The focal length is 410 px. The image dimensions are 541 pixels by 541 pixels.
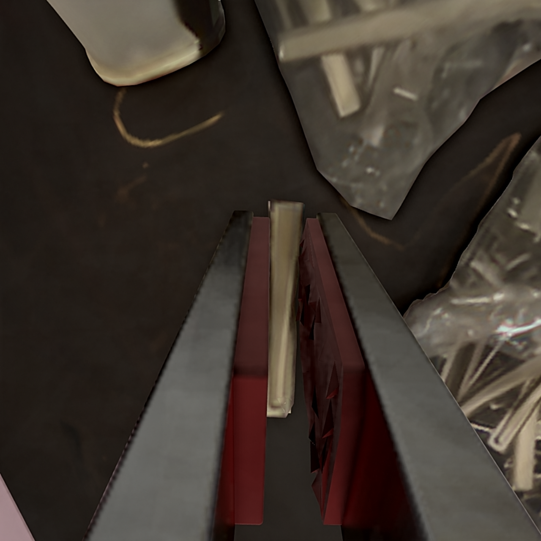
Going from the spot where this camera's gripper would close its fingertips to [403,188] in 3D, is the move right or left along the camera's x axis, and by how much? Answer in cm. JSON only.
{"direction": "right", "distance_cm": 3.4}

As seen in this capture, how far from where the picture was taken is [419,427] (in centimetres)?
2.9

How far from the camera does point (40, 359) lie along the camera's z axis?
0.12 meters

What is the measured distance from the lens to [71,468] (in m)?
0.12

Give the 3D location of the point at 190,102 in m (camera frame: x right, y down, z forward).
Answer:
(-0.023, -0.047, 0.116)

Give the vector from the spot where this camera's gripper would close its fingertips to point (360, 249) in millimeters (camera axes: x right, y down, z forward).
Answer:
(24, -6, 41)

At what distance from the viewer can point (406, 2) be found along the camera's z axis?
0.361 feet

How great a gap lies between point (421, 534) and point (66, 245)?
11.8cm

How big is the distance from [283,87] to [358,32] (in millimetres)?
24

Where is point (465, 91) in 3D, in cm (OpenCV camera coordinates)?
(5.3, -4.8, 11.2)

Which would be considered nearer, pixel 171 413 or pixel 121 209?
pixel 171 413

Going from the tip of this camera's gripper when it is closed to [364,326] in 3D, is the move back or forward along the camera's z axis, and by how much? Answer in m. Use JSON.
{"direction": "back", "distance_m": 0.038}

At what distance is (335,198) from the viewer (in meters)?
0.12

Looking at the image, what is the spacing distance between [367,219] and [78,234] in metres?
0.08

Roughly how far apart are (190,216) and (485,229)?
81 mm

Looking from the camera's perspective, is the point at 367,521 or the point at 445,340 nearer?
the point at 367,521

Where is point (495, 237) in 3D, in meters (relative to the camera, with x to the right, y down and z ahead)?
(0.060, -0.009, 0.111)

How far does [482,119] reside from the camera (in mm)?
118

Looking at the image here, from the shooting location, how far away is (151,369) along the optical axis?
120mm

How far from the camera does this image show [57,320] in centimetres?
11.9

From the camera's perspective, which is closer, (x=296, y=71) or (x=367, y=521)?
(x=367, y=521)

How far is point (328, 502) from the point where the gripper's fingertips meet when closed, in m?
0.04

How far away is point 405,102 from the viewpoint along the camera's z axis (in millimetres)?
111

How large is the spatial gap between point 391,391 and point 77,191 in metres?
0.11
